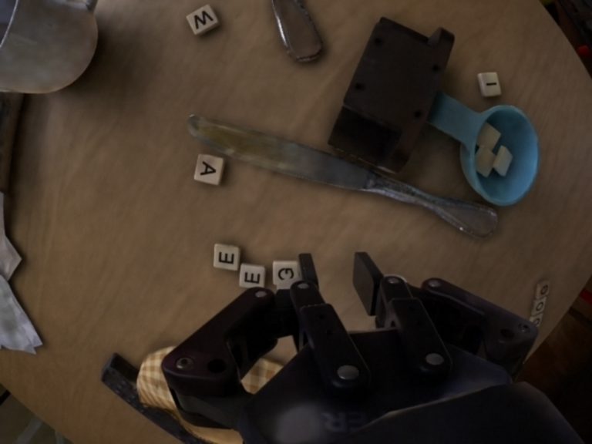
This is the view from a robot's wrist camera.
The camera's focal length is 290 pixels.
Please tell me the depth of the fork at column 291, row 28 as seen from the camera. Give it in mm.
about 164 mm
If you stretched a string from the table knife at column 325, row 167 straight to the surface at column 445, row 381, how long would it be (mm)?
about 151 mm
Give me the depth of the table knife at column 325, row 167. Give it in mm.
about 192 mm
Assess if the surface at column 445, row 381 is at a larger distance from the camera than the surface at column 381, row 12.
no
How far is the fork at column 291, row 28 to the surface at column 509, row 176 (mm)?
about 197 mm
